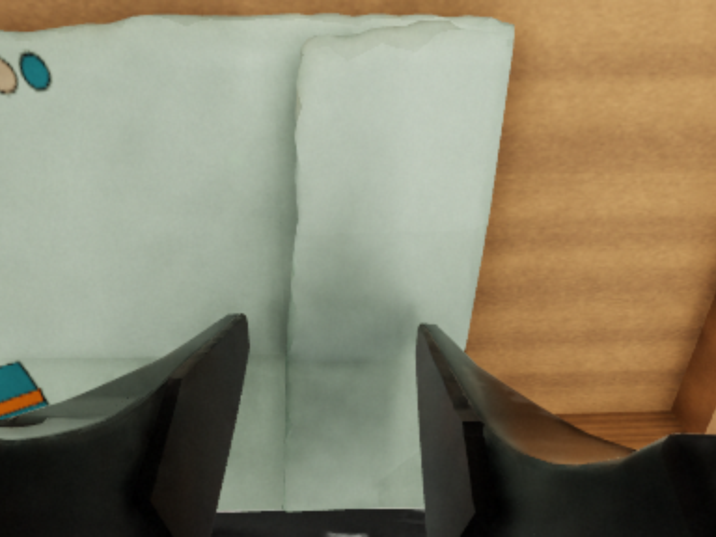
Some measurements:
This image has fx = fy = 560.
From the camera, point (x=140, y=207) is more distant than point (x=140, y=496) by 6.0 cm.
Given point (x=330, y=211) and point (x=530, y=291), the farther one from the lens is point (x=530, y=291).
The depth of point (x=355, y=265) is 14.7 cm.
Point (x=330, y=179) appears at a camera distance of 13.3 cm.
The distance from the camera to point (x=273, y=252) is 15.4 cm.
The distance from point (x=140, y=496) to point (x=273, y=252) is 8.0 cm.
